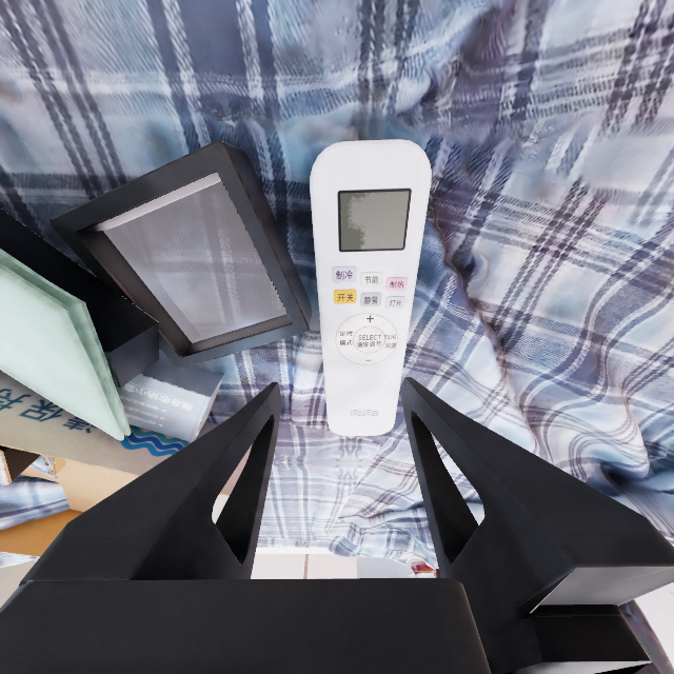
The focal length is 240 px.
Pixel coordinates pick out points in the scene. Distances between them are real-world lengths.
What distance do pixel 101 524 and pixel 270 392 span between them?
60 mm

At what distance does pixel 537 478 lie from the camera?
0.050m

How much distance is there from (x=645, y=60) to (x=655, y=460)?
25.7 cm

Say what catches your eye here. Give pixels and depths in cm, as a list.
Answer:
- white remote control [361, 361]: 12.2 cm
- green rectangular slab [42, 336]: 7.6 cm

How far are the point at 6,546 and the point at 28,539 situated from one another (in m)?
0.011

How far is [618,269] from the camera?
0.111m

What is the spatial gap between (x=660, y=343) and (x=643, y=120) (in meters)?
0.120

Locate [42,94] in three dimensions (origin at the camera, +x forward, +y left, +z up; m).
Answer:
(0.079, 0.097, 0.080)

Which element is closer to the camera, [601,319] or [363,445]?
[601,319]

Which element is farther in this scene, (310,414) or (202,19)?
(310,414)

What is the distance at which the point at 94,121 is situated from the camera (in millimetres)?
83

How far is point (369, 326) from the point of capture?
0.111 metres

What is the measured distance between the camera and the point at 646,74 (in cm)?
7.7

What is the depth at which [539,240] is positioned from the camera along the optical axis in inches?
4.13

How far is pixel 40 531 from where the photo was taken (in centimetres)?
20.8

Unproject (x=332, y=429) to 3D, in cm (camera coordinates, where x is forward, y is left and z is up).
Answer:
(15.1, 0.3, -5.8)

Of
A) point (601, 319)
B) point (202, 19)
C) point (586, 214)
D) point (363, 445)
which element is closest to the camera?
point (202, 19)

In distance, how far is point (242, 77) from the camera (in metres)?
0.076
